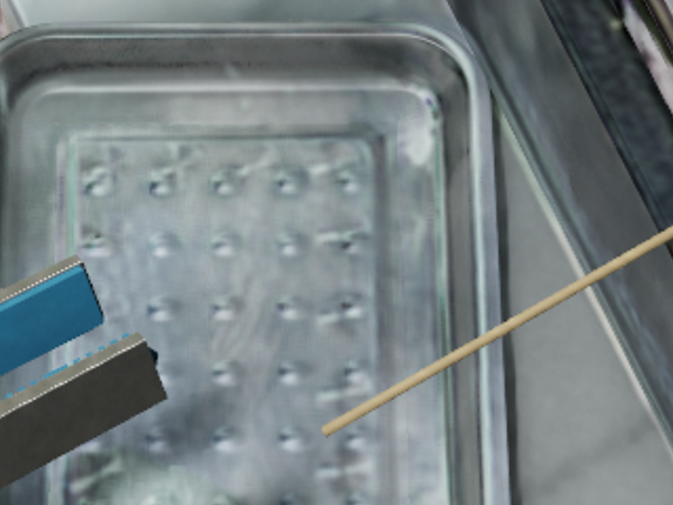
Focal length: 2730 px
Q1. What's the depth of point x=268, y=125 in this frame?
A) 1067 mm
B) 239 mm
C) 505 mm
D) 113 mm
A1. A)

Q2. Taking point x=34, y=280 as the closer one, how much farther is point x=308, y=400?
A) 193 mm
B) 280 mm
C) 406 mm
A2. A)

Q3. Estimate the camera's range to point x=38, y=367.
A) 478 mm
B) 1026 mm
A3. B)

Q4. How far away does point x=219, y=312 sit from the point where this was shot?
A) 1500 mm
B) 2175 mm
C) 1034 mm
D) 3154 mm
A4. C)

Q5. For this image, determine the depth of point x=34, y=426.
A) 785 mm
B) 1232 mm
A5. A)

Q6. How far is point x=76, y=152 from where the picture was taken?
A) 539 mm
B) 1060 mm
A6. B)

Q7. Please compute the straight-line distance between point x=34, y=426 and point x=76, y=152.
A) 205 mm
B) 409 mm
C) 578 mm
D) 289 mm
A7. D)

